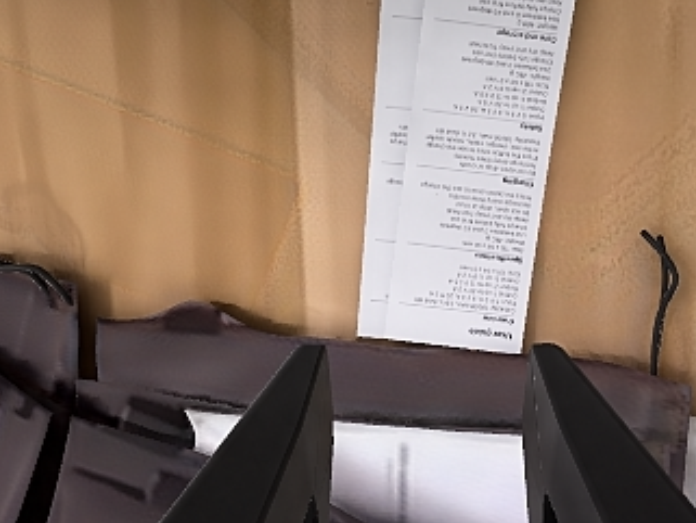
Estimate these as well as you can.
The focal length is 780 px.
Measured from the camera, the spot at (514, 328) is 26.7 centimeters away.
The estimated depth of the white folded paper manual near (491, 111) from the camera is 25.1 centimeters.
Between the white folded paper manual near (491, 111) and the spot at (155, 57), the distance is 11.3 centimeters.
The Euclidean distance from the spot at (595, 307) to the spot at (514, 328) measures 3.0 centimeters.
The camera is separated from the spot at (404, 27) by 24.6 centimeters.
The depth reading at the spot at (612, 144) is 25.2 centimeters.
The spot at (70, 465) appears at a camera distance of 27.9 centimeters.
